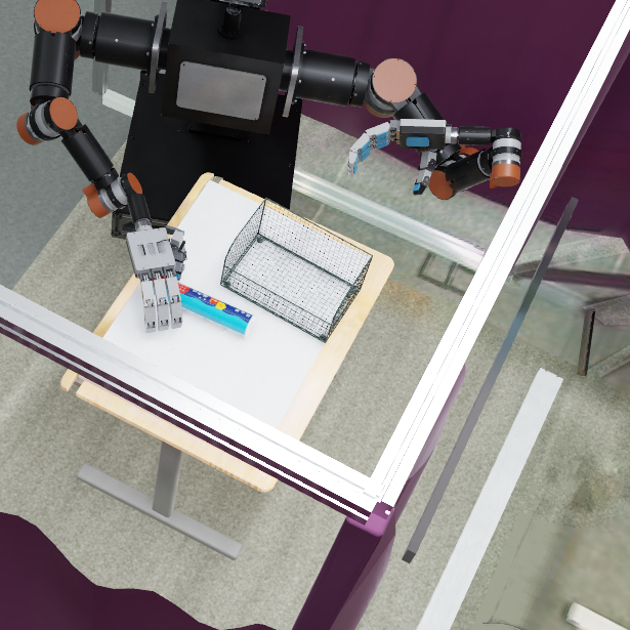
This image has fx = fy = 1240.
the blue plastic wrap roll at (196, 303) z distance from camera (metres) ... 3.2
depth reading for the black wire basket at (354, 290) (metres) ... 3.2
camera range to the spot at (261, 312) (metres) ... 3.2
